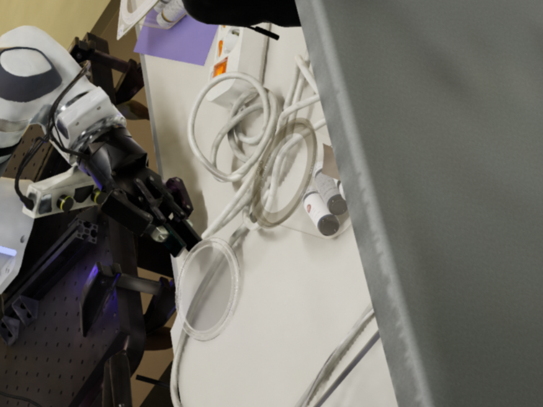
Q: depth of the point at <188, 46>
Use m.
A: 2.59 metres
Q: How much farther from the viewer is the point at <145, 361> than the point at <496, 335>, in m?
A: 2.98 metres
Q: Depth check: which is nearer the camera, the point at <68, 223> or the tangled cables seen at <296, 82>?
A: The tangled cables seen at <296, 82>
Q: Tell me the distance between the camera and the point at <206, 157>. Use m.
A: 2.43 metres
Q: Give me the depth of the point at <380, 388>. Use m.
A: 1.91 metres
Q: Need depth of the point at <255, 260> from the camera. Use m.
A: 2.23 metres
